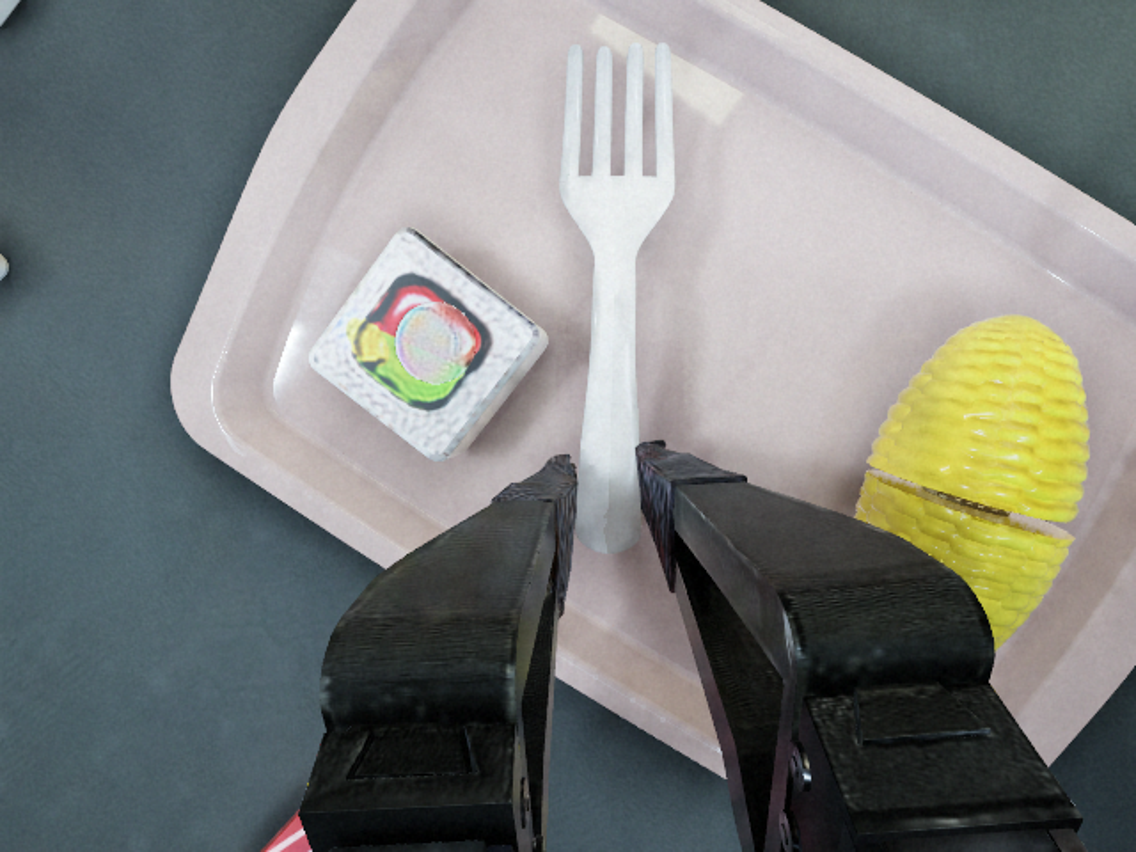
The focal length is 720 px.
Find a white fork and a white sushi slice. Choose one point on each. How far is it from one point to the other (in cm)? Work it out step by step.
White fork: at (606, 489), depth: about 14.8 cm
White sushi slice: at (444, 334), depth: about 15.2 cm
Gap across the image: about 4.7 cm
Depth gap = 15.2 - 14.8 = 0.4 cm
Distance = sqrt(gap across the image^2 + depth gap^2) = sqrt(4.7^2 + 0.4^2) = 4.7 cm
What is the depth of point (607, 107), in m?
0.144
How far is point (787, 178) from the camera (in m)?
0.167
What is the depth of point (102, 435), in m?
0.183
